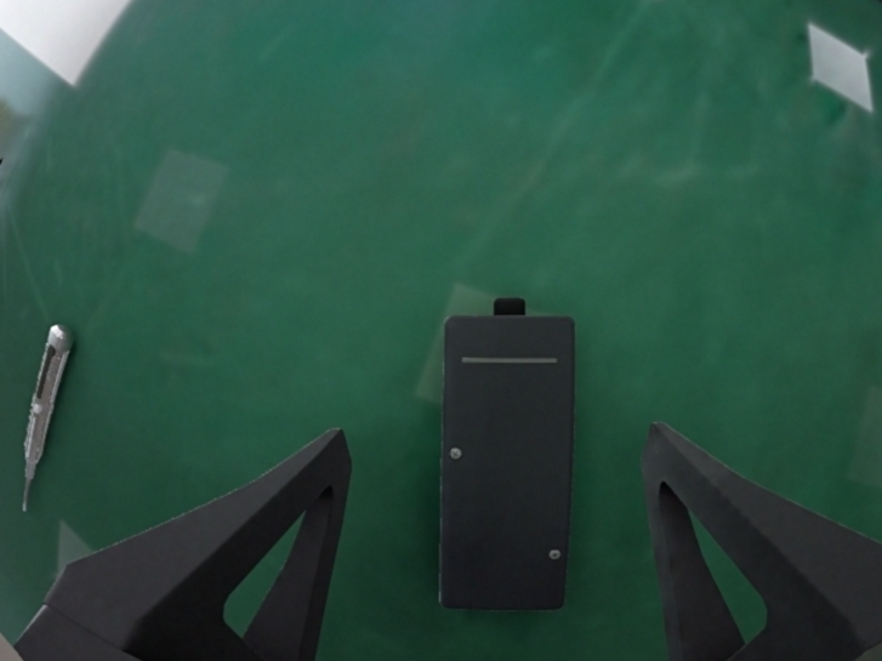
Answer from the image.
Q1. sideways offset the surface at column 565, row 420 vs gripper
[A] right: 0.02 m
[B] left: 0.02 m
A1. [A] right: 0.02 m

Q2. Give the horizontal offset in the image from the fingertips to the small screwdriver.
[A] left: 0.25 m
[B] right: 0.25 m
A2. [A] left: 0.25 m

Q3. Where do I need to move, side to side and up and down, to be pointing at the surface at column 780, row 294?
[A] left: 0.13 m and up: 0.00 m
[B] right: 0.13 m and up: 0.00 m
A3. [B] right: 0.13 m and up: 0.00 m

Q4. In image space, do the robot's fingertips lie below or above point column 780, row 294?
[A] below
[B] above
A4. [A] below

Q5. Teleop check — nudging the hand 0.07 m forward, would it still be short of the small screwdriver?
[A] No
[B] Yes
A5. [A] No

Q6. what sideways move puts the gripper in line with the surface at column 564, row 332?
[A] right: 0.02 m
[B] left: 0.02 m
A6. [A] right: 0.02 m

